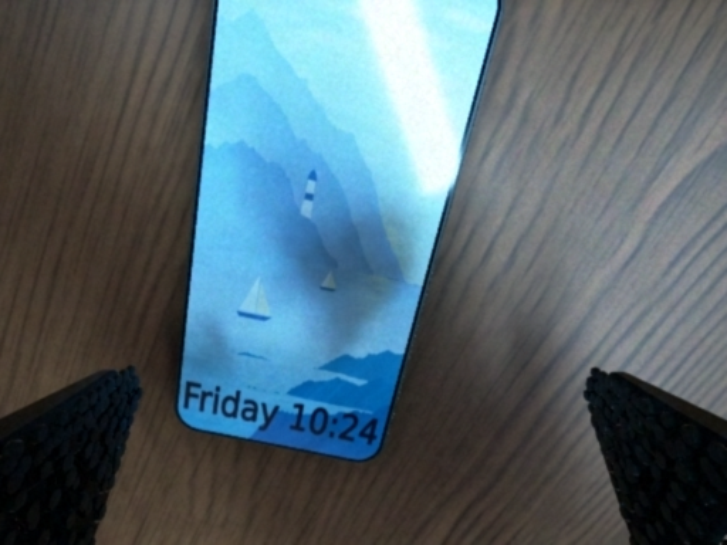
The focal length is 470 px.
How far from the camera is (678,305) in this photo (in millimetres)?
156

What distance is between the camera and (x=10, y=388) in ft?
0.562

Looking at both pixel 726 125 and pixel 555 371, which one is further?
pixel 555 371

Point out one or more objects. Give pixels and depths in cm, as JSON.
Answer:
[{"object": "phone", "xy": [338, 111], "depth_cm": 13.0}]

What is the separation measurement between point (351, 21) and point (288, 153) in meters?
0.038

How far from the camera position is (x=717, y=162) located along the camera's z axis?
0.464 feet

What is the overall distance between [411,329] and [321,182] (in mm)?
54

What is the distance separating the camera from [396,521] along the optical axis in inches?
7.38

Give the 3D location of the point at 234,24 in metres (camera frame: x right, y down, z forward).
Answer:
(-0.034, -0.066, 0.124)

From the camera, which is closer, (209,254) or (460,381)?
(209,254)

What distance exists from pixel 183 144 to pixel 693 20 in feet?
0.492

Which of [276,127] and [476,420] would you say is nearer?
[276,127]

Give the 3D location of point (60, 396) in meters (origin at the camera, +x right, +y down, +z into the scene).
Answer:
(-0.049, 0.020, 0.075)

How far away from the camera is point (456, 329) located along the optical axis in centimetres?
16.0

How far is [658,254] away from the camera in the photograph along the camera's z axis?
15.1 centimetres

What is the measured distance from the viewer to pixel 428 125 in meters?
0.131

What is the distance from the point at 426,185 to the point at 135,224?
0.094m

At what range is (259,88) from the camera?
129mm
